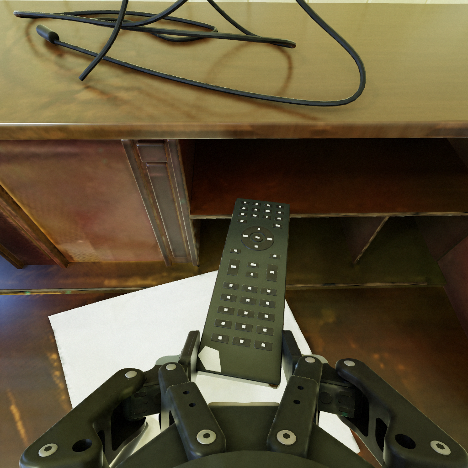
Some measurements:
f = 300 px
[INFO] far object the black remote control vs the black cable: black cable
[INFO] true width of the black remote control (cm): 5.0
